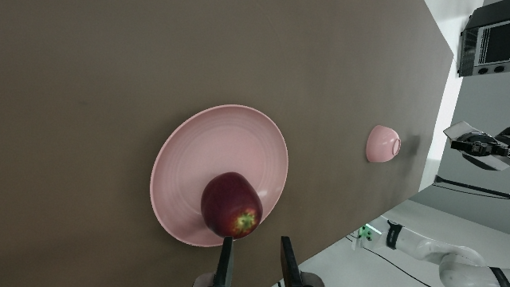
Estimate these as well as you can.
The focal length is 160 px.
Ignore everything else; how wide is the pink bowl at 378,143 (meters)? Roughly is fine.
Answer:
roughly 0.11 meters
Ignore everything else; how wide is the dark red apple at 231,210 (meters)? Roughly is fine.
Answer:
roughly 0.07 meters
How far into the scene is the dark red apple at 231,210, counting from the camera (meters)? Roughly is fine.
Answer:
roughly 0.17 meters
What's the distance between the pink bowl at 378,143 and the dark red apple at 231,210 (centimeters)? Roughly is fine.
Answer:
roughly 49 centimeters
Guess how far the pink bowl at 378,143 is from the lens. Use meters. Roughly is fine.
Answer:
roughly 0.47 meters
